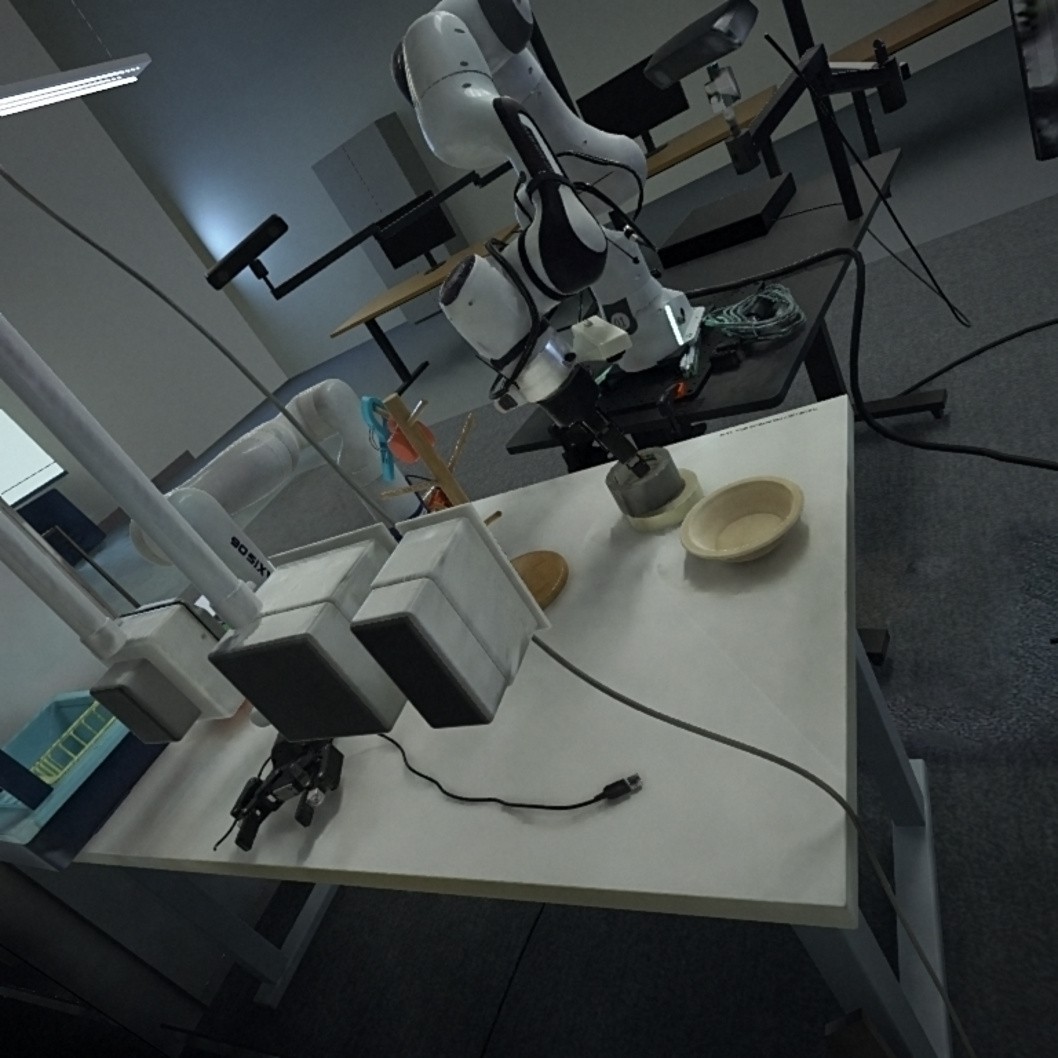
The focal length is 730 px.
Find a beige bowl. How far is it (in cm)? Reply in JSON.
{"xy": [737, 511], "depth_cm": 96.2}
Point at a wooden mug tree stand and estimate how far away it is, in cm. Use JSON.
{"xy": [416, 433], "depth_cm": 95.7}
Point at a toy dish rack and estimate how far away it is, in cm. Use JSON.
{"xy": [47, 779], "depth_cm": 114.7}
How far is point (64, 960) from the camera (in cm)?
151.4
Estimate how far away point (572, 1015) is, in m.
1.313
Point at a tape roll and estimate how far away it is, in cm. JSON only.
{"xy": [642, 522], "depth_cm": 104.3}
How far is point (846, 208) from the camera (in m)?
1.594
